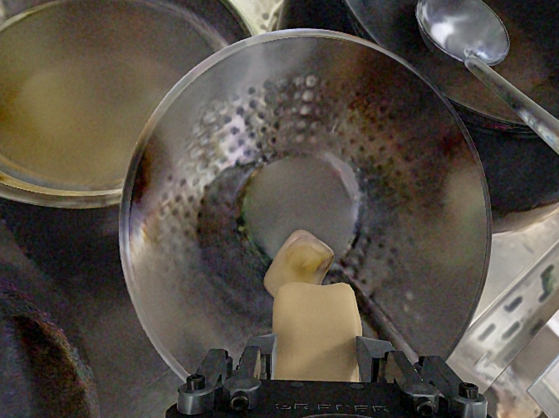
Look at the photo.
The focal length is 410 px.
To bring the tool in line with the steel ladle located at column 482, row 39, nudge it right.
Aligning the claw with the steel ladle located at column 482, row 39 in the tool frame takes 0.208 m to the right and 0.285 m up.
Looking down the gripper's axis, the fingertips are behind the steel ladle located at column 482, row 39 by 0.276 m.
